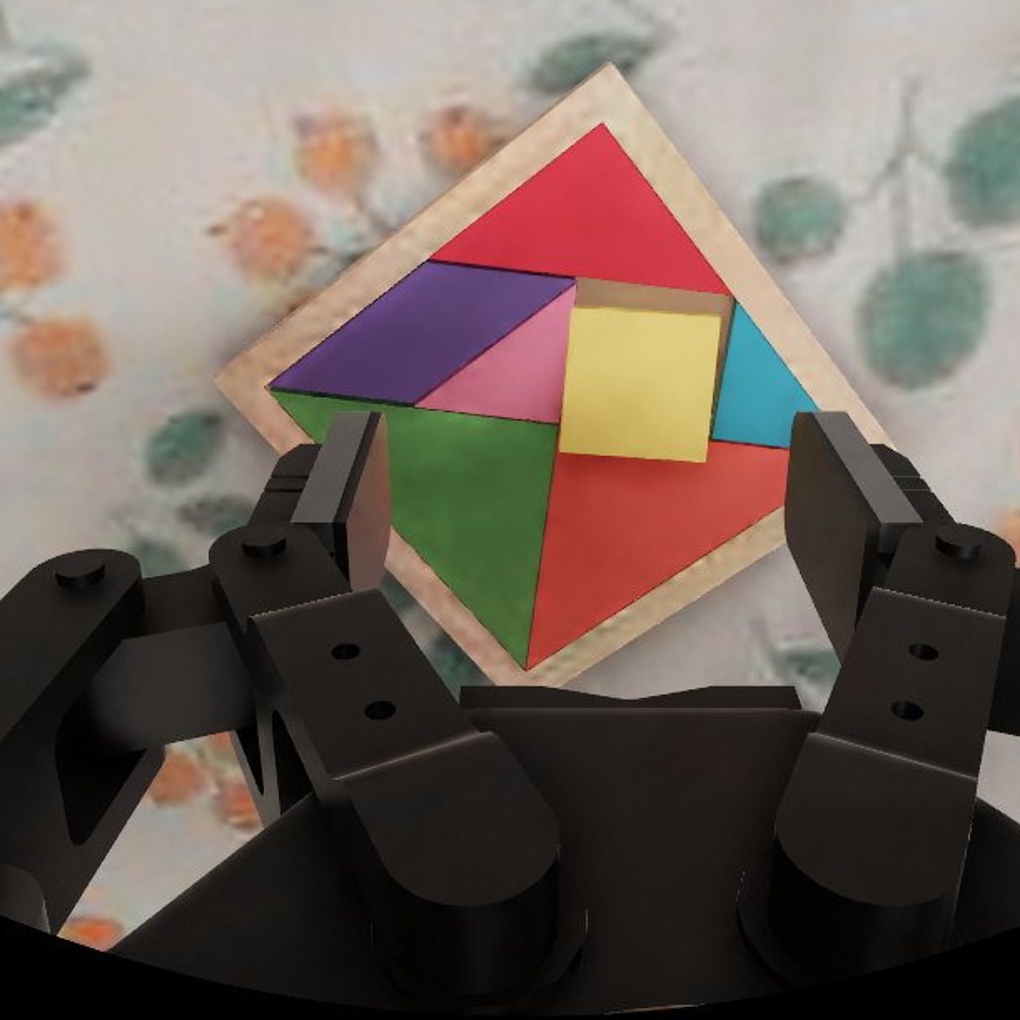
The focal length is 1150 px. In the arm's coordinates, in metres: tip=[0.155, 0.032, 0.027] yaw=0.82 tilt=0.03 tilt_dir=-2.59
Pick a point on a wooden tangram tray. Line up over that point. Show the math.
Wooden tangram tray: at (284, 341)
Going straight down, the gripper lands at: (579, 279)
Error right in the picture ≈ -0.069 m
Error up in the picture ≈ -0.014 m
Picture right, in the arm's axes = (cos(yaw), sin(yaw)) = (cos(0.82), sin(0.82)) = (0.682, 0.731)
Picture up, in the arm's axes = (-sin(yaw), cos(yaw)) = (-0.731, 0.682)
Move = error right × picture right + error up × picture up = -0.069 × (0.682, 0.731) + (-0.014) × (-0.731, 0.682) = (-0.037, -0.060) m
Target = tip + move = (0.155, 0.032) + (-0.037, -0.060) = (0.118, -0.028) m
Length of the move = √((-0.037)² + (-0.060)²) = 0.070 m
Already lined up (within 0.02 m)? 0.070 ≥ 0.02, so no
